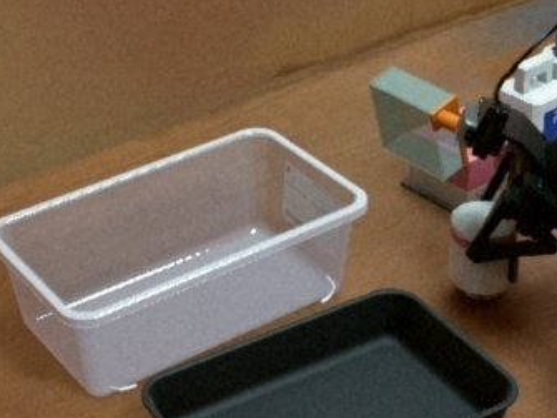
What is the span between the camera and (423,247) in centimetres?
140.4

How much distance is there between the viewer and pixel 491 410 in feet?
3.688

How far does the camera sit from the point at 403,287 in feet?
4.423

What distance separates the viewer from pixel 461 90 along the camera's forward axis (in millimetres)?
1681

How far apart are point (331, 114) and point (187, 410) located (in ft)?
1.798

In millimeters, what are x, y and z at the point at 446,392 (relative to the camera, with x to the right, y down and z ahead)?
(142, 154, 1212)

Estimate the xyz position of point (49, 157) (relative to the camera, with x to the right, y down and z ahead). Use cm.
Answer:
(-25.2, -5.7, 154.5)

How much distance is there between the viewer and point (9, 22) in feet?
4.726

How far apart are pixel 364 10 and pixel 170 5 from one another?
0.285 meters

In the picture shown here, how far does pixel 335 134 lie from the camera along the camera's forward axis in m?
1.599

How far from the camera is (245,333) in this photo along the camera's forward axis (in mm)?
1292

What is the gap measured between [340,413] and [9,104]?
1.730 ft

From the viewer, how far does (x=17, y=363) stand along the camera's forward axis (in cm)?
126.1
